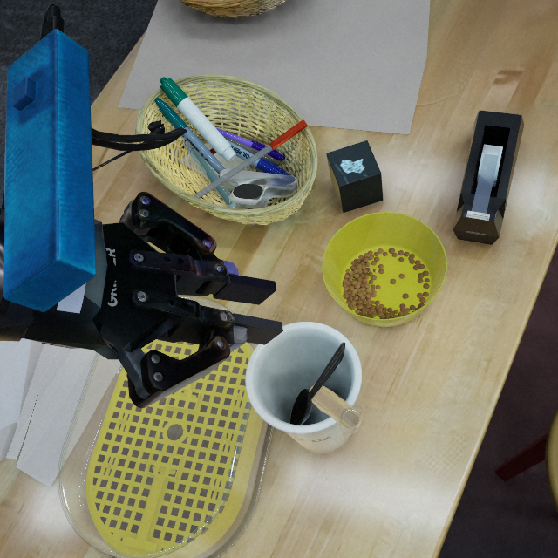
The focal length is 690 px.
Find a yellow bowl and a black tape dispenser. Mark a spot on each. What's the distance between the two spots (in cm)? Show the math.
Yellow bowl: at (428, 242), depth ≈ 68.7 cm
Black tape dispenser: at (479, 215), depth ≈ 65.1 cm
Gap in the image plane ≈ 4.7 cm
Depth gap = 68.7 - 65.1 = 3.6 cm
Total distance = sqrt(gap in the image plane^2 + depth gap^2) = sqrt(4.7^2 + 3.6^2) = 5.9 cm
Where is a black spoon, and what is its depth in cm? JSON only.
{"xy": [302, 402], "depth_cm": 63.1}
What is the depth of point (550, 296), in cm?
168.8
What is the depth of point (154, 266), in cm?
39.9
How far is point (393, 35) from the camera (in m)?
0.866
